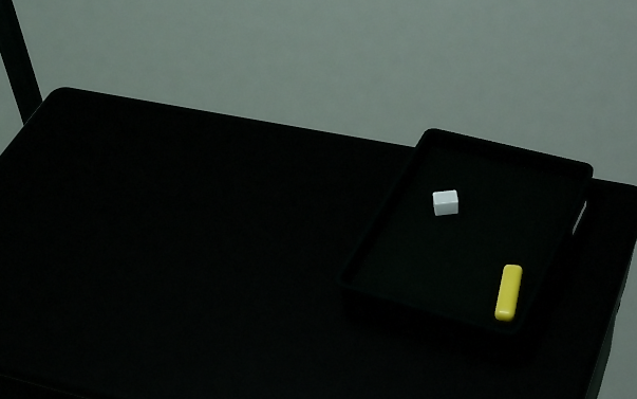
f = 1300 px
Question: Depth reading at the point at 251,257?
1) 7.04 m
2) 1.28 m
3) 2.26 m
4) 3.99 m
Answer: 3) 2.26 m

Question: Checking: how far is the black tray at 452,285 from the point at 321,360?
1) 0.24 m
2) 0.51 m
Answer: 1) 0.24 m

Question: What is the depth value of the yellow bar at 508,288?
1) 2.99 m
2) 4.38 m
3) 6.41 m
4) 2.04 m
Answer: 4) 2.04 m

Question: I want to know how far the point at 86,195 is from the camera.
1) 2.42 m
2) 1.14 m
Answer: 1) 2.42 m

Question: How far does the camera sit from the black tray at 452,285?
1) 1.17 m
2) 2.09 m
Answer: 2) 2.09 m

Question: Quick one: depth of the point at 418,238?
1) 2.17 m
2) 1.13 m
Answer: 1) 2.17 m

